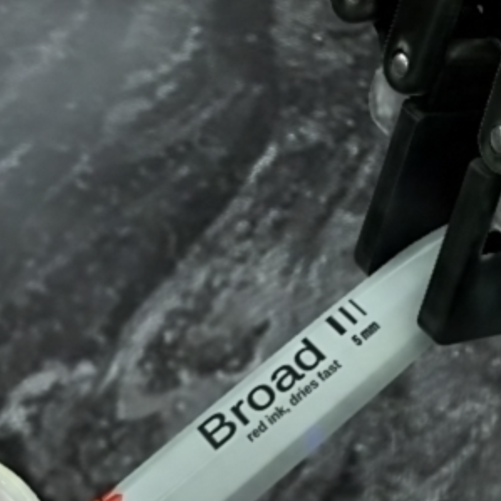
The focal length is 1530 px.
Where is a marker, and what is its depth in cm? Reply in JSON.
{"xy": [183, 483], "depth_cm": 28.0}
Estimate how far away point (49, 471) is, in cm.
51.4
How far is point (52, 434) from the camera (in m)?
0.524
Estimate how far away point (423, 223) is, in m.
0.298
